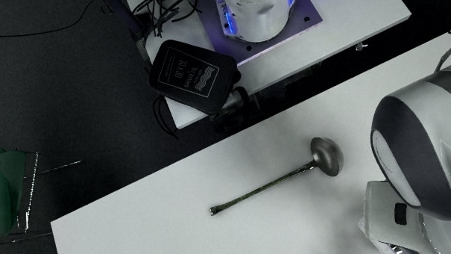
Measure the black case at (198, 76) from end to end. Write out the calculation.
Physical size ≈ 20.7 cm
Endpoints: (155, 58), (231, 90)
Size in the image = √((231 - 155)² + (90 - 58)²) = 82 px
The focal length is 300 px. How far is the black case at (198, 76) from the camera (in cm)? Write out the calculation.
Distance from the camera = focal length · physical size / size in the image = 300 · 20.7 / 82 = 75.7 cm
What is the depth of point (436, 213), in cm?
23.2
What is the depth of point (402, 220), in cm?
30.6
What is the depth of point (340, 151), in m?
0.601
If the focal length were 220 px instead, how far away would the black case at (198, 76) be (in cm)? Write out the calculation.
Distance from the camera = focal length · physical size / size in the image = 220 · 20.7 / 82 = 55.5 cm
